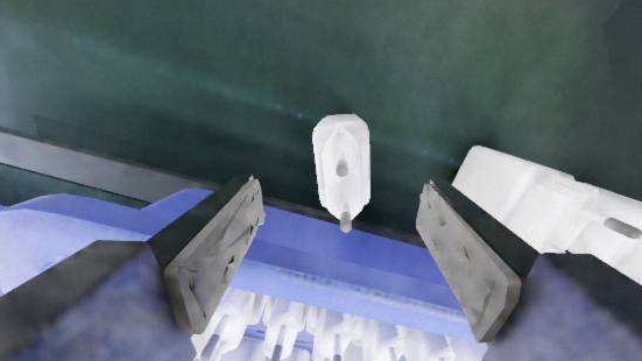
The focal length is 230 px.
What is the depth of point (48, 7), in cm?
12.5
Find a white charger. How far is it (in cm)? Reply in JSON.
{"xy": [339, 148], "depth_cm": 8.2}
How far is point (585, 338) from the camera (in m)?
0.03
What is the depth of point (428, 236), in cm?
6.3
